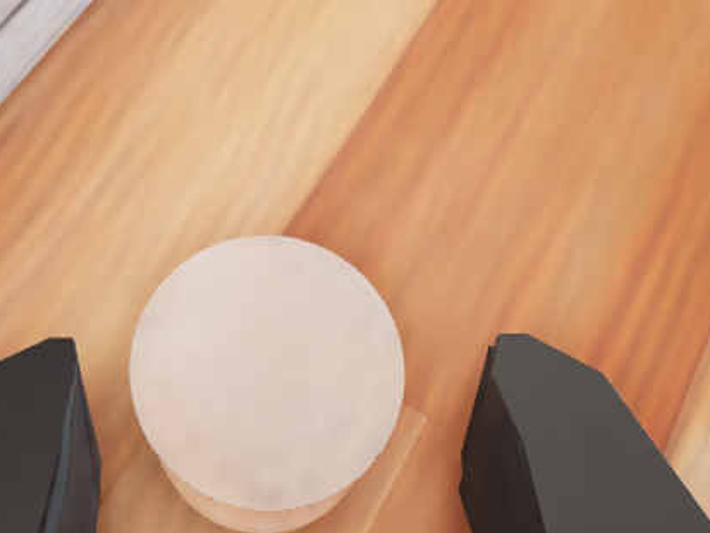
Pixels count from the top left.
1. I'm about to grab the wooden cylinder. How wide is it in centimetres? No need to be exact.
I'd put it at 3 centimeters.
